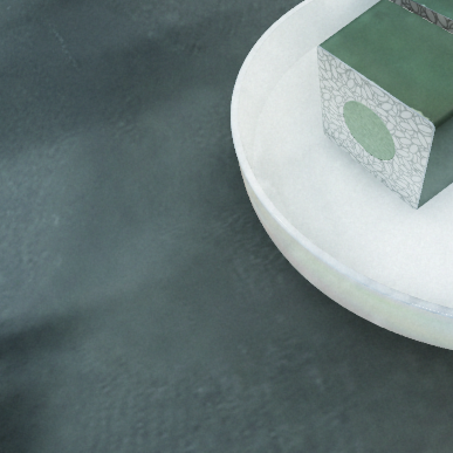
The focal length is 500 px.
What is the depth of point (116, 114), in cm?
19.3
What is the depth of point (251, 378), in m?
0.124
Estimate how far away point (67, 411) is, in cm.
13.2
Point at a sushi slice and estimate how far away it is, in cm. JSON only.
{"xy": [447, 107], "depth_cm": 10.4}
